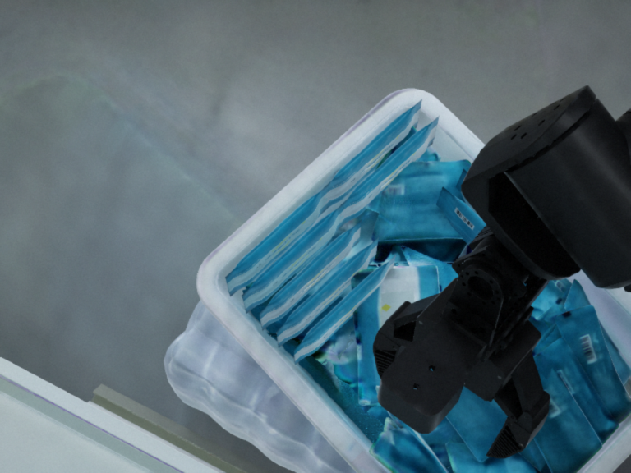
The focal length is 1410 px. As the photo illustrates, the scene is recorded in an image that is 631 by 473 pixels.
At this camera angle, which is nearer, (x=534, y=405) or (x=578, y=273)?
(x=534, y=405)

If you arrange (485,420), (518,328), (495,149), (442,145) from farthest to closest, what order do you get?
(442,145), (485,420), (518,328), (495,149)

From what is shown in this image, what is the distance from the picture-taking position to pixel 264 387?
1515 mm

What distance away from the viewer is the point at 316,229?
136.0 centimetres

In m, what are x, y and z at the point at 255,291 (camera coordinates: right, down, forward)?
(-0.058, 0.053, 1.362)

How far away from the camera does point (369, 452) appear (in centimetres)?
132.3

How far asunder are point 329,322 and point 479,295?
0.37m

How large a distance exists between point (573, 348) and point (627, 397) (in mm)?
82

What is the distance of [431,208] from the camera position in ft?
4.71

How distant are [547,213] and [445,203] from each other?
501 mm

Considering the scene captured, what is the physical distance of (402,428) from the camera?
1.33 meters

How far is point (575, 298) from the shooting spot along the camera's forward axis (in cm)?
141.2

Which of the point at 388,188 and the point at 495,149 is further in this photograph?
the point at 388,188

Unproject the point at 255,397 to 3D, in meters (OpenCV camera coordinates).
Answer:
(-0.064, 0.171, 1.509)

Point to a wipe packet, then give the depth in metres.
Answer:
(579, 329), 1.382 metres

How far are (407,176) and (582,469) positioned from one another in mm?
336

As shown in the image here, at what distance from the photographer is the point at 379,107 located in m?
1.44

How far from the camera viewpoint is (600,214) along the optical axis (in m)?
0.89
